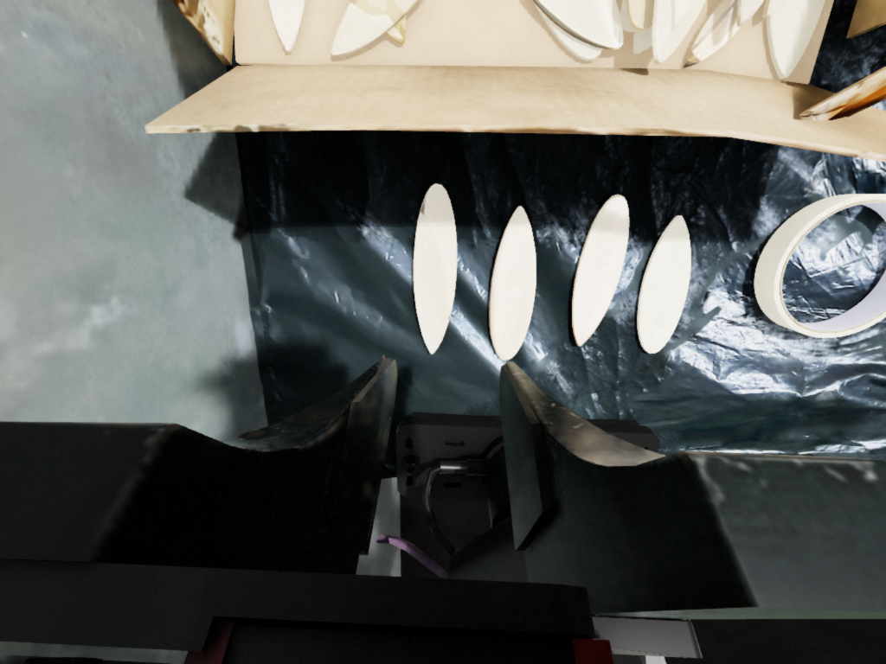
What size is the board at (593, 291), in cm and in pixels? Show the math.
Physical size ≈ 10.5 cm
Edges: (580, 346), (618, 194)
Apparent size = √((618 - 580)² + (346 - 194)²) = 157 px
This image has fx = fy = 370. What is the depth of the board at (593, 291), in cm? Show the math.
Depth = focal length × physical size / apparent size = 370 × 10.5 / 157 = 24.7 cm
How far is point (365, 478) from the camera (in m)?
0.108
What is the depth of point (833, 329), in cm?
25.1
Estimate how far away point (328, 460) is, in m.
0.083
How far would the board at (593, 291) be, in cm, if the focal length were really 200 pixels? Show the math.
Depth = focal length × physical size / apparent size = 200 × 10.5 / 157 = 13.4 cm
